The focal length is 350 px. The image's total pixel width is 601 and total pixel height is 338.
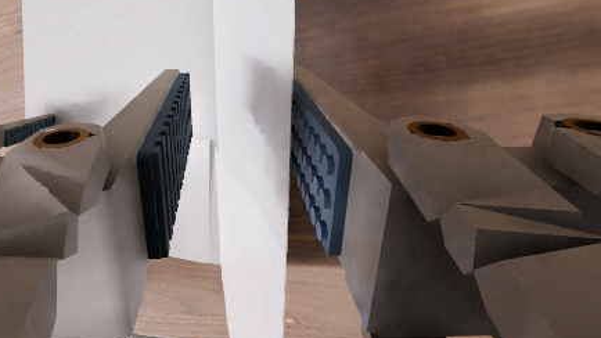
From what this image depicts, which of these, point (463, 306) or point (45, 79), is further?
point (45, 79)

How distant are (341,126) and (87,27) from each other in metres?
0.35

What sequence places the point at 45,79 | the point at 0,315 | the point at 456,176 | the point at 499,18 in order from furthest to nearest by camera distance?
the point at 45,79
the point at 499,18
the point at 456,176
the point at 0,315

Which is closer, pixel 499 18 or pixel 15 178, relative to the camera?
pixel 15 178

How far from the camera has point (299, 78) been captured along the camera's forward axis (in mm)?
87

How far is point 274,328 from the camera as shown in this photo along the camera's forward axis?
0.303 ft

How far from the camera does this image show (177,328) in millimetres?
351

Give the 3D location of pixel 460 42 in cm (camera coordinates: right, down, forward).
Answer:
(10.7, -9.3, 27.4)

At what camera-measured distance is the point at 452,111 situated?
0.930ft

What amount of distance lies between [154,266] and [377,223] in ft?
1.14

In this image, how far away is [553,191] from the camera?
0.03 meters

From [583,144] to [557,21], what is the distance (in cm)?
27.6

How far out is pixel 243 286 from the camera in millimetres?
153

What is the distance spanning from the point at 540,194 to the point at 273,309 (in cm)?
7.4

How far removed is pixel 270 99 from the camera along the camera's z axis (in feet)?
0.32

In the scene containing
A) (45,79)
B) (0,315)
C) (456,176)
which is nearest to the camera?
(0,315)

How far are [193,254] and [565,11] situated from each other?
33.4 cm

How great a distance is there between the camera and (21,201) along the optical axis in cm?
2.6

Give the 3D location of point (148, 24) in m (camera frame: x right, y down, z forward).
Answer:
(-0.140, -0.132, 0.285)

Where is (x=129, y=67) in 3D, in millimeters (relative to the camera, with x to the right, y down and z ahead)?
(-164, -96, 298)

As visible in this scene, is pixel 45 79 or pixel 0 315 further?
pixel 45 79

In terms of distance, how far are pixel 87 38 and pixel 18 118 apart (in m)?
0.13

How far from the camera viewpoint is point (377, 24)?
0.28 meters
